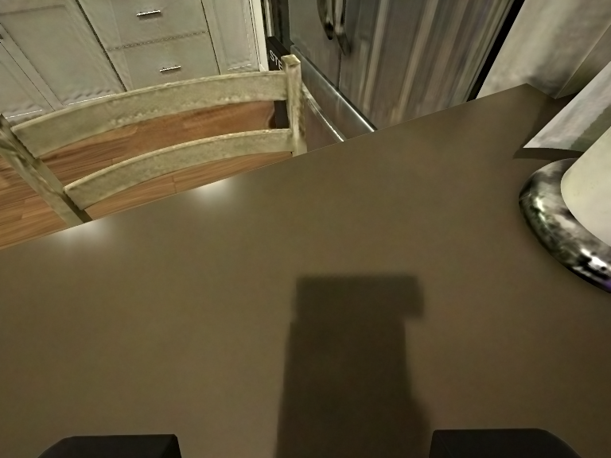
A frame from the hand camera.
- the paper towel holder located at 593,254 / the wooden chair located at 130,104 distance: 22.7 inches.
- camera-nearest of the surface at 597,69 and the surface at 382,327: The surface at 382,327.
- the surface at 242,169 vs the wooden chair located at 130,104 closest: The wooden chair located at 130,104.
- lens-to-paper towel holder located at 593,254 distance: 9.7 inches.
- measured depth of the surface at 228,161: 67.5 inches.
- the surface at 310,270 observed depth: 10.4 inches.
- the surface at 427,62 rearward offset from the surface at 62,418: 13.7 inches.
